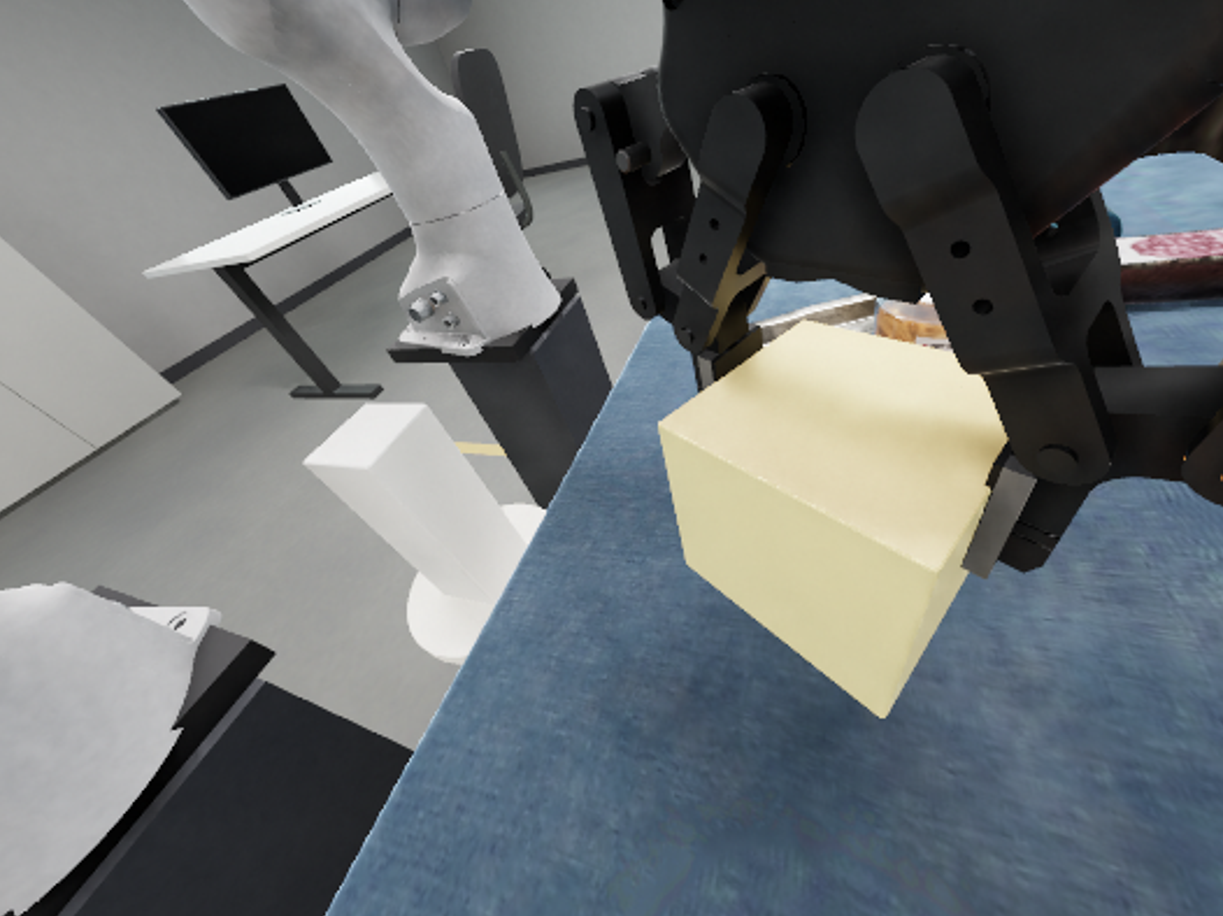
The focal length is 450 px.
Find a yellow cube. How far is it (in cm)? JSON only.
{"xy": [819, 470], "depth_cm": 9.7}
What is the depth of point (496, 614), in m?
0.279
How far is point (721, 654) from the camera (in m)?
0.232
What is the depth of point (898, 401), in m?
0.110
